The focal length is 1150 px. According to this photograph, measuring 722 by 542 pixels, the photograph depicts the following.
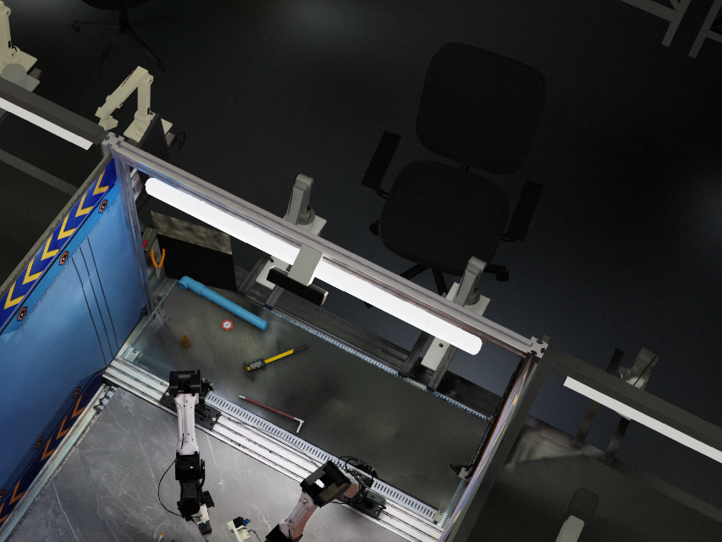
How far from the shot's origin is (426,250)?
14.785 ft

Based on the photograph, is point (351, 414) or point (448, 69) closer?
point (351, 414)

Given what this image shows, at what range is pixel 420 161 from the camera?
4715 millimetres

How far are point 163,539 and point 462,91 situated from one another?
196.1cm

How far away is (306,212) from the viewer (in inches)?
159.80

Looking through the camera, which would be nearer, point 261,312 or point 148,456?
point 148,456

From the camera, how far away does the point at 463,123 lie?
14.643 feet

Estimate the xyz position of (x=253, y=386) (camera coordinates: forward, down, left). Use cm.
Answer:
(386.1, 38.7, 36.0)

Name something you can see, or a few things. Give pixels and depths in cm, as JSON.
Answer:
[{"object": "caliper", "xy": [259, 362], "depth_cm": 388.6}, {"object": "blue pipe", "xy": [224, 304], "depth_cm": 396.8}]

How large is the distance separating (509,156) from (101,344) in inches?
69.49

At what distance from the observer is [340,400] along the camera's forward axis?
3859mm

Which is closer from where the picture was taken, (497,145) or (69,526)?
(69,526)

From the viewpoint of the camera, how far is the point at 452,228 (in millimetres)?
4566

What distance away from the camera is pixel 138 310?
12.768 ft

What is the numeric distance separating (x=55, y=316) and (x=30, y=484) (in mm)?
711

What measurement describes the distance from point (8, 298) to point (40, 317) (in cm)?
23.9

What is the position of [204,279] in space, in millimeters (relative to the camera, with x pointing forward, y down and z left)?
(4047, 28, 549)

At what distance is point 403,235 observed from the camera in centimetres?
453.4
